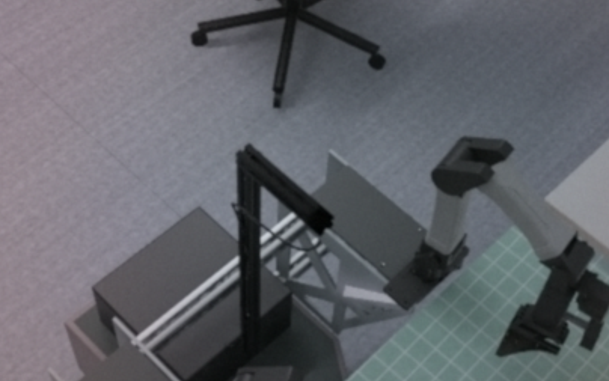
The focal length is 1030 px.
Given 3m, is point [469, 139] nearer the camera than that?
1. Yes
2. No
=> 1. Yes
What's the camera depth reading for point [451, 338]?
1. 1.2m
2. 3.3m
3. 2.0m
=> 3. 2.0m
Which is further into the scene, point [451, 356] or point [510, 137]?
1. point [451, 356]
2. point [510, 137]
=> 2. point [510, 137]
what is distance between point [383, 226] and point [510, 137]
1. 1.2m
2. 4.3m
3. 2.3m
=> 1. 1.2m
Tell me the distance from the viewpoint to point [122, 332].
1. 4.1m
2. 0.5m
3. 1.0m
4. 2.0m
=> 4. 2.0m
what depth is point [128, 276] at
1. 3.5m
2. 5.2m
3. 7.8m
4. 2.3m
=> 4. 2.3m
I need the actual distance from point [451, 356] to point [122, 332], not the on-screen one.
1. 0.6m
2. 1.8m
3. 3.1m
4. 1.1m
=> 1. 0.6m
